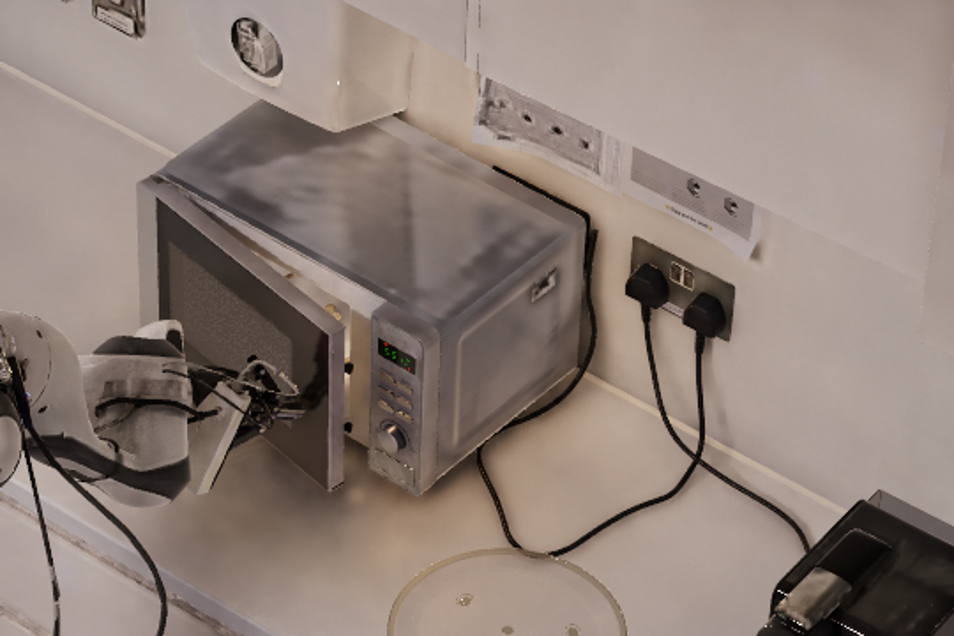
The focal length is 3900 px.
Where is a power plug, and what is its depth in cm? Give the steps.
Pixel: (638, 288)
Opposite edges: (630, 275), (660, 305)
Apparent size = √((660 − 630)² + (305 − 275)²) = 42 px
Actual size ≈ 4.9 cm
Distance = focal length × actual size ÷ apparent size = 3900 × 4.9 ÷ 42 = 455.0 cm
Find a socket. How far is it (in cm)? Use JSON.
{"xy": [659, 257], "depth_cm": 453.7}
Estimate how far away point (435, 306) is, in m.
4.419
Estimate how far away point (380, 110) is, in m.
4.640
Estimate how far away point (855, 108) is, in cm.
381.4
